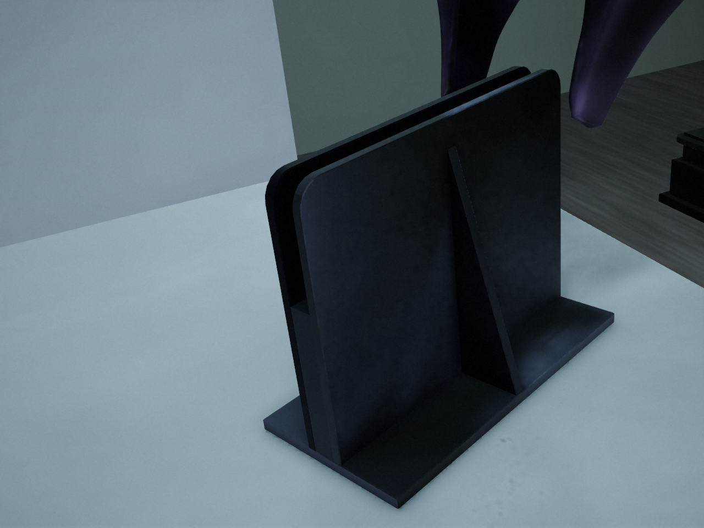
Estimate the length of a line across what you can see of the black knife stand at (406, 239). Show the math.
Actual size ~ 13.2 cm
Endpoints: (360, 132), (488, 430)
Size in pixels = sqrt((488 - 360)**2 + (430 - 132)**2) = 324 px
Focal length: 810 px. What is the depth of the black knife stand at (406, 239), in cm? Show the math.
Depth = focal length * actual size / size in pixels = 810 * 13.2 / 324 = 33.0 cm
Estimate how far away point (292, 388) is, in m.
0.379
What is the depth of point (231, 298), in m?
0.465
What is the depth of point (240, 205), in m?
0.590
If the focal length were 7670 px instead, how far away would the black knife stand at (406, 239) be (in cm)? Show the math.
Depth = focal length * actual size / size in pixels = 7670 * 13.2 / 324 = 312.5 cm
